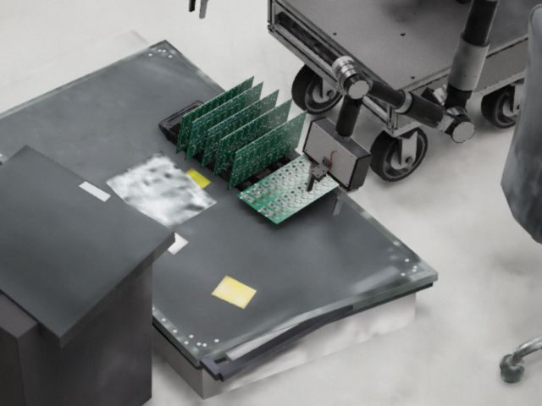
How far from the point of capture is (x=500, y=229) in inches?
184.05

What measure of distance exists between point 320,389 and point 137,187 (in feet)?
2.137

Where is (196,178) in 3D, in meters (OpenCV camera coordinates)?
(-0.172, -0.055, 4.565)

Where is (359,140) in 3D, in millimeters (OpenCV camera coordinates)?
(219, -154, 4923)

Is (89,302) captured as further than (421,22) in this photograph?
No

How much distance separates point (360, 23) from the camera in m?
4.658

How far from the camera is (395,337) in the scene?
14.465 feet

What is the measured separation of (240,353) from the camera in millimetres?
4149

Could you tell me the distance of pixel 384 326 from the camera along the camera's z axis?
440.2 cm

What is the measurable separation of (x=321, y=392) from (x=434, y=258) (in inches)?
19.79

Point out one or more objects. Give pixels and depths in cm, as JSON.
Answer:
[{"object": "green circuit panel", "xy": [266, 153], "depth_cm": 451.1}, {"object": "black slotted rack", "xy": [165, 128], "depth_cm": 465.4}]

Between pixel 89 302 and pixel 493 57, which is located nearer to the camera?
pixel 89 302

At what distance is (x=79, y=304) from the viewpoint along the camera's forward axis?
3.844 m

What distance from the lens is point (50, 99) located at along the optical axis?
15.712 ft

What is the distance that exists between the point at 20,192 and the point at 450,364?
3.328 ft

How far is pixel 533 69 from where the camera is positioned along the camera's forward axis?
3.934 m

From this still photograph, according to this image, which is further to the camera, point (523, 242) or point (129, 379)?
point (523, 242)

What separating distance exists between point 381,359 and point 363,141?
750 millimetres
